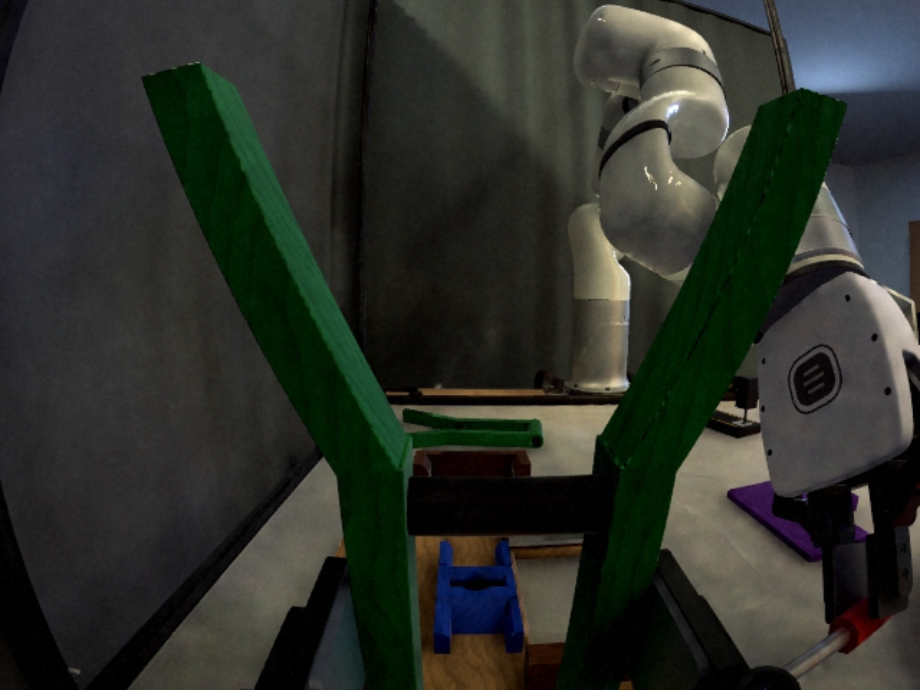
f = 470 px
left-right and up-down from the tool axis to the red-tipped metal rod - Right: 16.2 centimeters, down: 6.2 centimeters
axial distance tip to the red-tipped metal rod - 1.4 centimeters
